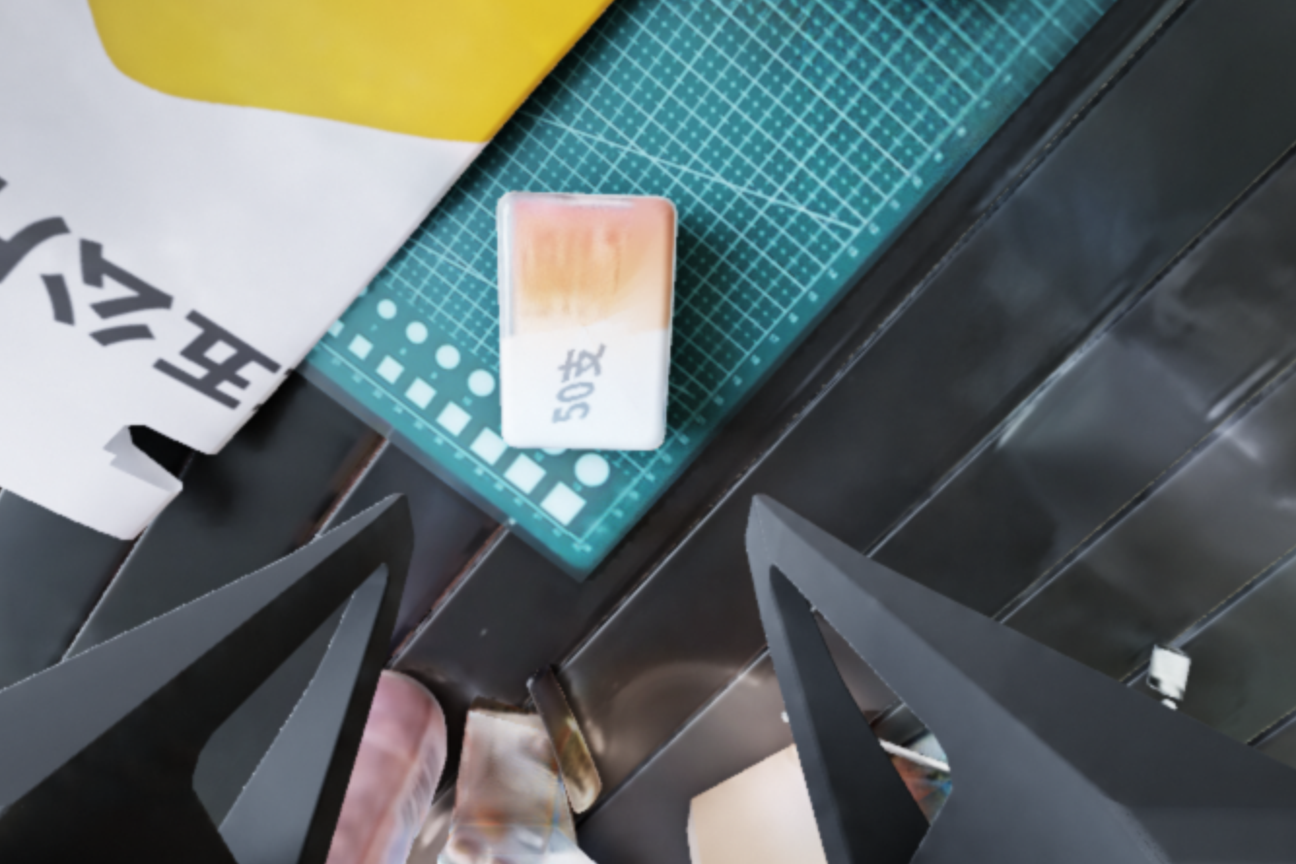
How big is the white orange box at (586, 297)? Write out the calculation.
Physical size ~ 7.7 cm
Endpoints: (586, 194), (586, 448)
Size in the image = 448 - 194 = 254 px
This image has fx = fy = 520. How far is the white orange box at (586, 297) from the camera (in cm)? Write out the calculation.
Distance from the camera = focal length * physical size / size in the image = 520 * 7.7 / 254 = 15.8 cm
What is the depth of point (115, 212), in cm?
16.4
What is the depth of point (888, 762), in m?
0.083
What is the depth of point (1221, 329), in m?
0.175
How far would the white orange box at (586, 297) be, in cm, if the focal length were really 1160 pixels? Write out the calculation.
Distance from the camera = focal length * physical size / size in the image = 1160 * 7.7 / 254 = 35.2 cm
